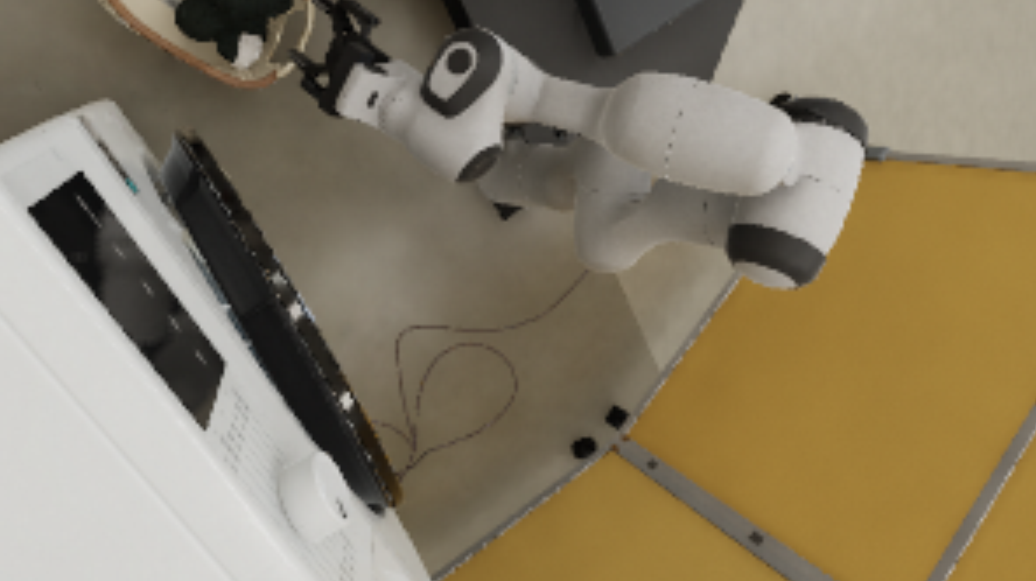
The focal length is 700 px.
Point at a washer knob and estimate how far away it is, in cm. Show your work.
Pixel: (313, 474)
Edges: (295, 462), (331, 535)
Span in pixels = √((331 - 295)² + (535 - 462)²) = 81 px
Actual span ≈ 5.2 cm
Depth = focal length × actual span / span in pixels = 700 × 5.2 / 81 = 44.9 cm
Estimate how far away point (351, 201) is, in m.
1.25
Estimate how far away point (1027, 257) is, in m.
1.18
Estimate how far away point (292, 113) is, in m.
1.18
